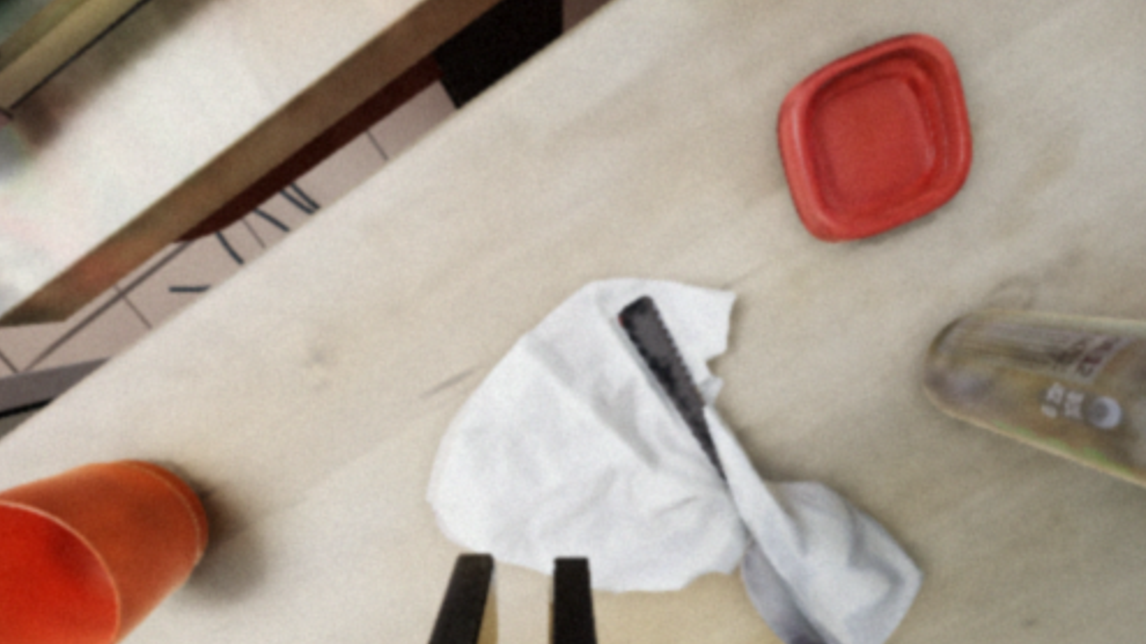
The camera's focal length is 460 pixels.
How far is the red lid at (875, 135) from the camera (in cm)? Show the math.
Physical size ≈ 6.5 cm
Opposite edges: (848, 53), (905, 224)
Size in the image = √((905 − 848)² + (224 − 53)²) = 180 px
Depth = focal length × physical size ÷ size in the image = 460 × 6.5 ÷ 180 = 16.6 cm
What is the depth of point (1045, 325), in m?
0.156
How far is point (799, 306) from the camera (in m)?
0.193
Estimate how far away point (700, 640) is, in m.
0.226
